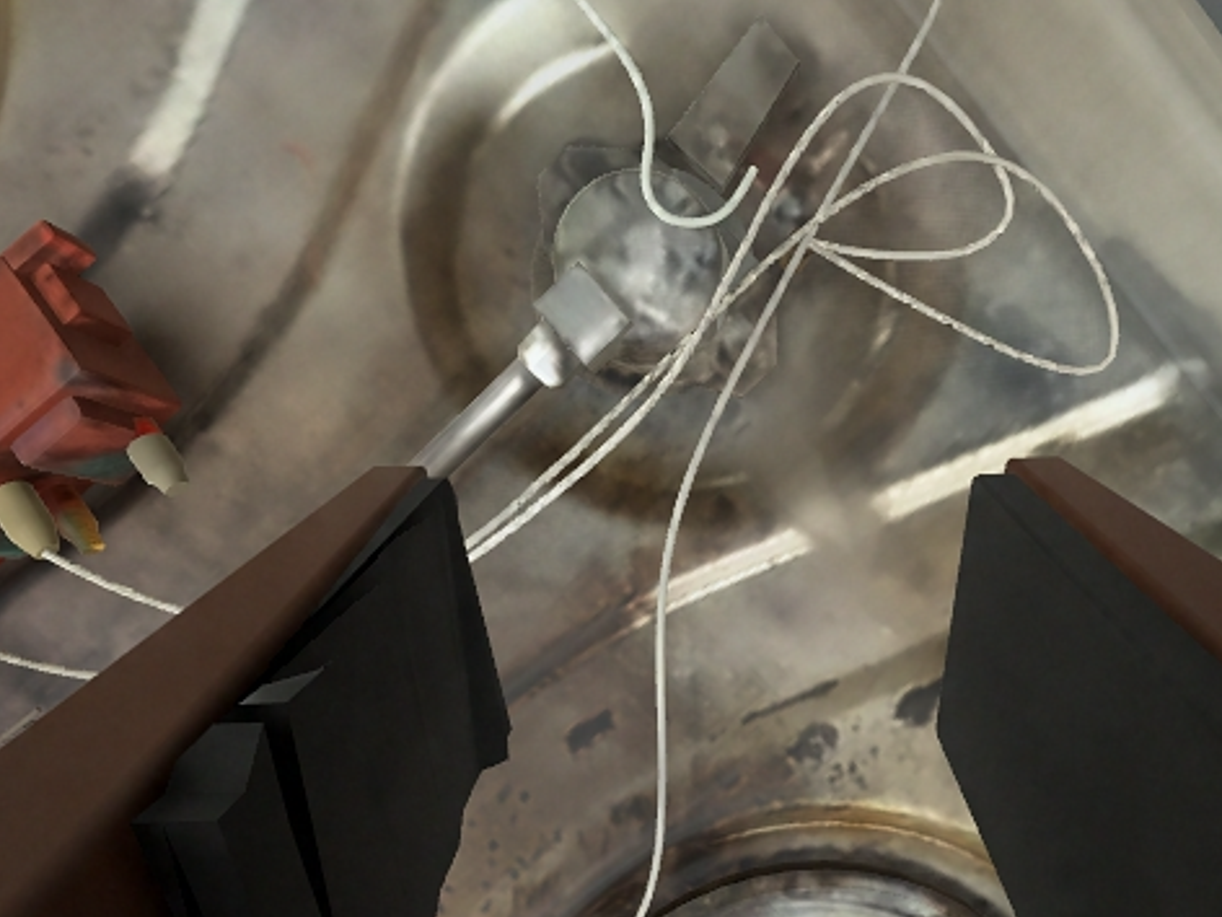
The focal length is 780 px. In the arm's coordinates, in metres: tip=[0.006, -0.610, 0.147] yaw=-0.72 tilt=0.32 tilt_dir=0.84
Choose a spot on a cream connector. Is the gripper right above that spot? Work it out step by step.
Cream connector: pixel (27, 532)
Where the gripper would land: (703, 517)
Error right in the picture ≈ -0.110 m
Error up in the picture ≈ 0.002 m
Picture right, in the arm's axes = (cos(yaw), sin(yaw)) = (cos(-0.72), sin(-0.72)) = (0.752, -0.659)
Picture up, in the arm's axes = (-sin(yaw), cos(yaw)) = (0.659, 0.752)
Move = error right × picture right + error up × picture up = -0.110 × (0.752, -0.659) + 0.002 × (0.659, 0.752) = (-0.081, 0.074) m
New position = tip + move = (0.006, -0.610) + (-0.081, 0.074) = (-0.075, -0.536) m
Distance to move = √((-0.081)² + 0.074²) = 0.110 m
Lined up (within 0.02 m)? 0.110 ≥ 0.02, so no
